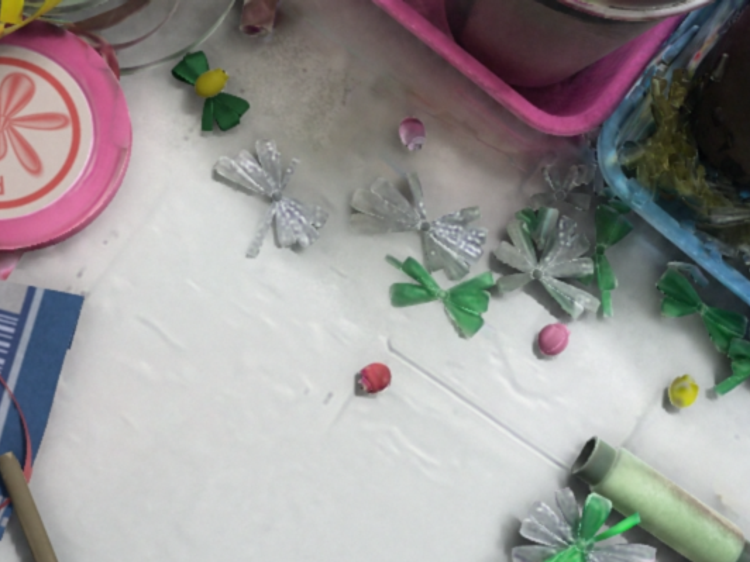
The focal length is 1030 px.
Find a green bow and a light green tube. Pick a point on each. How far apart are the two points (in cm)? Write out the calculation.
Green bow: pixel (464, 307), depth ≈ 31.3 cm
Light green tube: pixel (678, 514), depth ≈ 30.4 cm
Gap across the image ≈ 8.7 cm
Depth gap = 31.3 - 30.4 = 0.9 cm
Straight-line distance = √(gap across the image² + depth gap²) = √(8.7² + 0.9²) = 8.7 cm
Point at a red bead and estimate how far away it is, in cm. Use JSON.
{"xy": [375, 373], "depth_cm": 30.1}
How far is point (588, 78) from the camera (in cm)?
32.8
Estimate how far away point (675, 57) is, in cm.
31.4
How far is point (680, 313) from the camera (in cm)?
32.2
